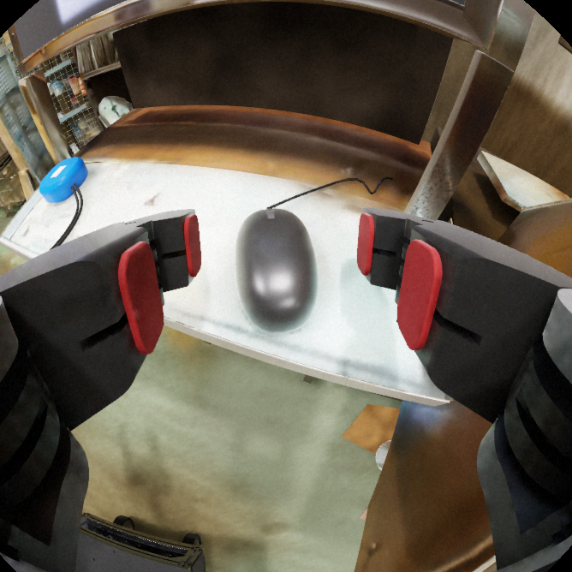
[INFO] the blue box @ <64, 177> distance from viewpoint (millimeters): 239
[INFO] extra depth of the spot at pixel <392, 506> over the spot at pixel <416, 223> (millimeters): 134
[INFO] the spot at pixel <285, 96> distance to camera (millimeters): 332
[INFO] straight-line distance the computer mouse @ <278, 259> to the blue box @ <64, 177> (millimeters): 321
[INFO] the computer mouse @ <278, 259> distance from lens (millimeters): 165
